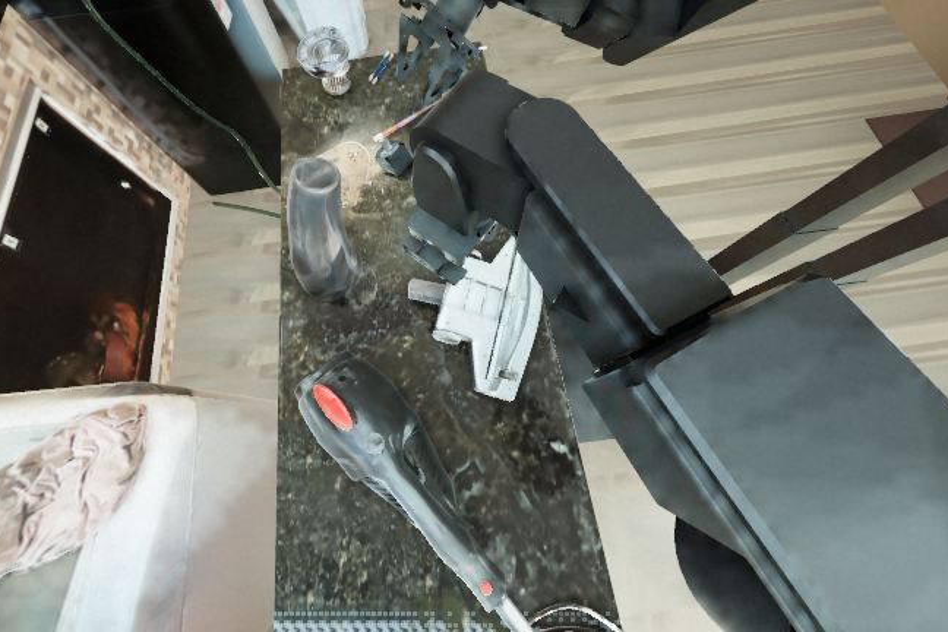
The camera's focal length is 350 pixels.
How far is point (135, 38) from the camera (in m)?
1.08
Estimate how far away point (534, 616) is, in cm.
37.2
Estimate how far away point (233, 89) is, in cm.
128.8
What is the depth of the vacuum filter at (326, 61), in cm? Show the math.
True span ≈ 7.6 cm
Edges: (313, 76), (346, 42)
Span in the image = sqrt((346 - 313)^2 + (76 - 42)^2) = 47 px
Depth = focal length * true span / span in the image = 350 * 7.6 / 47 = 56.6 cm
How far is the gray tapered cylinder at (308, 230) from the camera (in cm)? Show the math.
True span ≈ 7.2 cm
Edges: (288, 236), (344, 222)
Span in the image = sqrt((344 - 288)^2 + (236 - 222)^2) = 58 px
Depth = focal length * true span / span in the image = 350 * 7.2 / 58 = 43.4 cm
